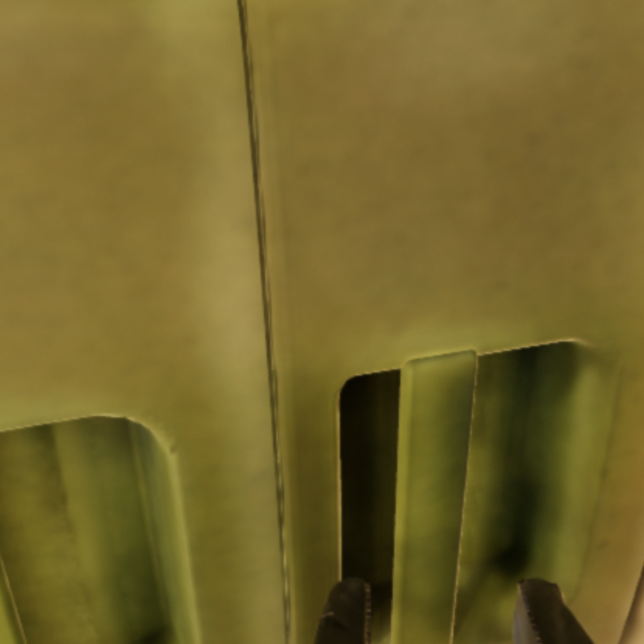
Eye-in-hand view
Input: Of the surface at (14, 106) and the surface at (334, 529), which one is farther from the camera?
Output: the surface at (334, 529)
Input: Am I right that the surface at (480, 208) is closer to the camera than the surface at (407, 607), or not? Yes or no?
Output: yes
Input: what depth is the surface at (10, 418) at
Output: 89mm
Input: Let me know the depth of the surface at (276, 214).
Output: 86mm
